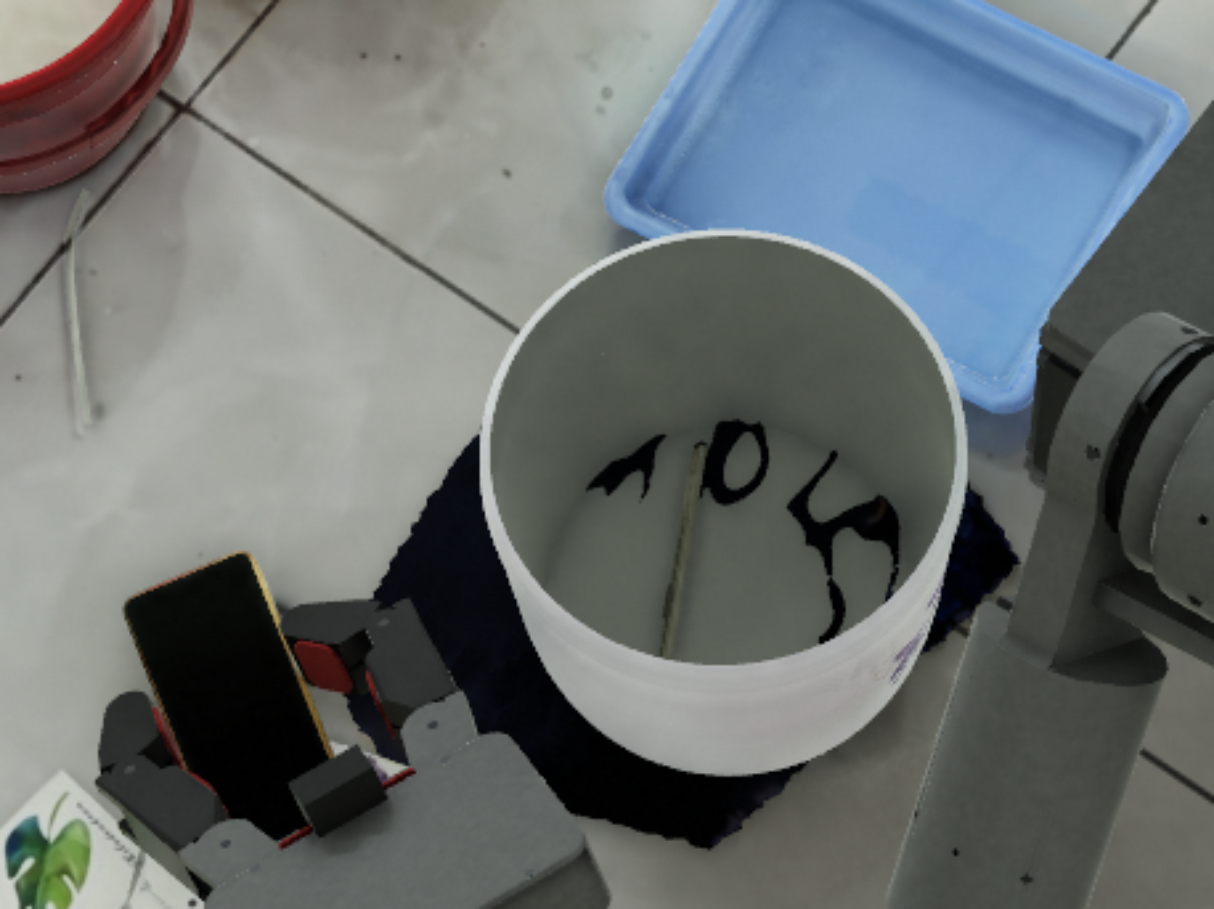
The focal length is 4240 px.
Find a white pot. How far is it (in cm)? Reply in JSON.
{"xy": [812, 380], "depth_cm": 227.6}
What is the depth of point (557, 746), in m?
2.279
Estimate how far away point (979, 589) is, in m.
2.293
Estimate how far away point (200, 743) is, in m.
2.263
